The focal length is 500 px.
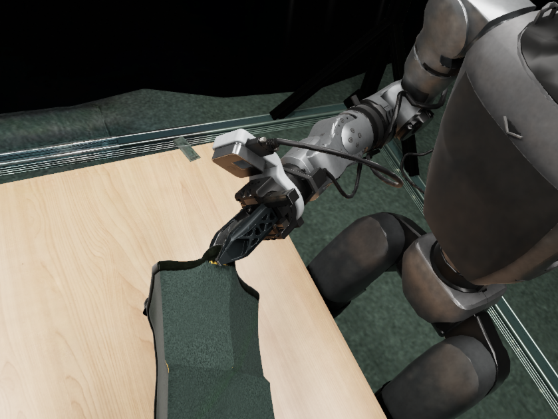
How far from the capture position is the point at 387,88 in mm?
662

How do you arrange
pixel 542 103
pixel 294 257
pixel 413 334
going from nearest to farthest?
pixel 542 103
pixel 294 257
pixel 413 334

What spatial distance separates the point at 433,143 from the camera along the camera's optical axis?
2020 mm

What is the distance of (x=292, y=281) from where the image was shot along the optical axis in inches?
30.41

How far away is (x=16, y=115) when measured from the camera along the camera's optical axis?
69.17 inches

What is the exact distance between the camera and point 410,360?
141.6 centimetres

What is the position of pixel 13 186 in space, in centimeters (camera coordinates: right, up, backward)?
(-41.3, 3.6, -79.8)

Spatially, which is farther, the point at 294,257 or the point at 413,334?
the point at 413,334

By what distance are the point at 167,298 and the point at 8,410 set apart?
0.330 metres

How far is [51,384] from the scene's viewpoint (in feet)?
2.068

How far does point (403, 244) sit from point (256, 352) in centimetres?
37.1

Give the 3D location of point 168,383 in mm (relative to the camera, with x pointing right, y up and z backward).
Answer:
(-85, -134, -389)

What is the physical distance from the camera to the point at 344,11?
6.267 ft

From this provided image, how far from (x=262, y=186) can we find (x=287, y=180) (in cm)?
3.0

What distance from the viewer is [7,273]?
0.710 metres

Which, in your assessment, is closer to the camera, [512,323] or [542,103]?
[542,103]

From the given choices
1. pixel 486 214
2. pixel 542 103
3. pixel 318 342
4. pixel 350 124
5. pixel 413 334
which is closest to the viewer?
pixel 542 103

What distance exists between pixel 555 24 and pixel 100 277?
63.8cm

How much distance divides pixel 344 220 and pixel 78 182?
1035 millimetres

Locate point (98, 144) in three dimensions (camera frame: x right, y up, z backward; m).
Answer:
(-0.594, 0.214, -1.670)

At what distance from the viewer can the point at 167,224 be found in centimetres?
80.0

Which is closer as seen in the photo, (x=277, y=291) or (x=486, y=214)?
(x=486, y=214)

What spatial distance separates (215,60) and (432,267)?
1.389 meters
